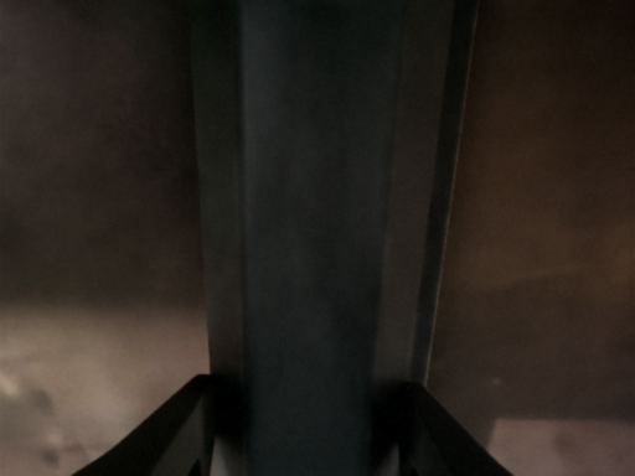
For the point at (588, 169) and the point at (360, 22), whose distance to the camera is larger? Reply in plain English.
The point at (588, 169) is the more distant one.
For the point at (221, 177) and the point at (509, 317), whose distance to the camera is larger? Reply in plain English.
The point at (509, 317) is the more distant one.
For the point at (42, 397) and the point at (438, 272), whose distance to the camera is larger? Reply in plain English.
The point at (42, 397) is the more distant one.
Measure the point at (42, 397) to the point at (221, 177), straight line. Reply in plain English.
My estimate is 0.107m.
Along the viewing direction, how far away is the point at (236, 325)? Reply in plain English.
Roughly 0.097m from the viewpoint.
